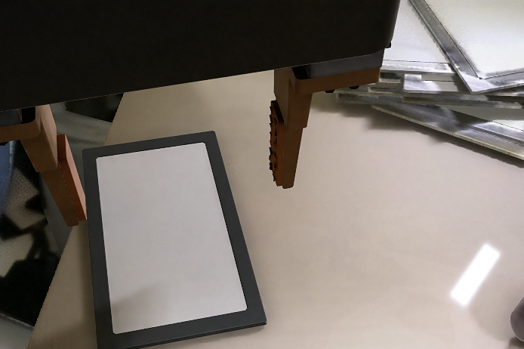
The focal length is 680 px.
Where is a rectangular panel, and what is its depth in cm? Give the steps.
Pixel: (178, 217)
Opposite edges: (89, 252), (240, 224)
Size in pixels = sqrt((240 - 89)^2 + (252 - 224)^2) = 154 px
True size: about 6.7 cm
Distance from the camera = focal length * true size / size in pixels = 680 * 6.7 / 154 = 29.6 cm
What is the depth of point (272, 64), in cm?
19.4
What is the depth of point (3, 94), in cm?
18.2
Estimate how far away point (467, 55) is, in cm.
34.6
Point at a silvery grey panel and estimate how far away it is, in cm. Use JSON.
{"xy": [446, 82], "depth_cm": 34.0}
